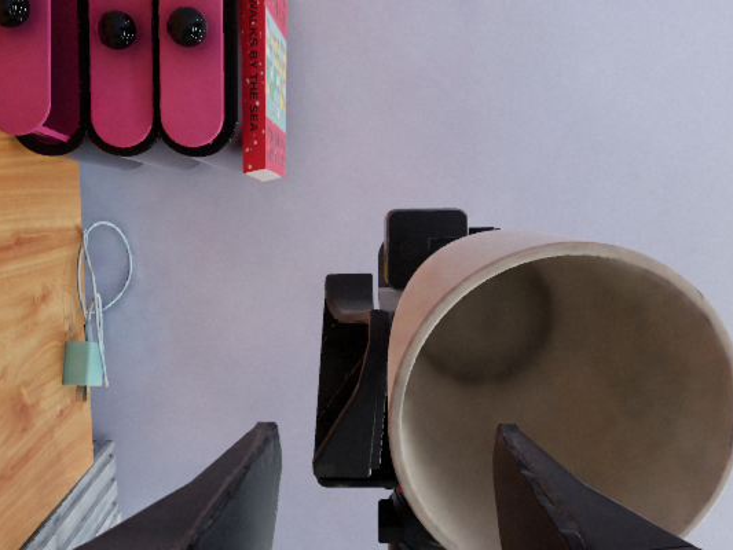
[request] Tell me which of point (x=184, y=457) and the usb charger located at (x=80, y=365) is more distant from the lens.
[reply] Point (x=184, y=457), it's more distant.
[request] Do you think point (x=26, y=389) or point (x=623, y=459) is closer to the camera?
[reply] Should be point (x=623, y=459).
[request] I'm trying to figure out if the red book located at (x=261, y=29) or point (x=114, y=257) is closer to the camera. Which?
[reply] I'd say the red book located at (x=261, y=29).
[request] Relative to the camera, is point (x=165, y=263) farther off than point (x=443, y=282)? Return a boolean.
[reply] True
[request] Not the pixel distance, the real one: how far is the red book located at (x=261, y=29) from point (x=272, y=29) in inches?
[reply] Approximately 1.8 in.
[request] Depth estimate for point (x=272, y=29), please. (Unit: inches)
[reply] About 26.9 in.
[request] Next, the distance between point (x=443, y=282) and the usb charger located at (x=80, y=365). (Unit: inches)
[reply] About 25.2 in, straight-line.
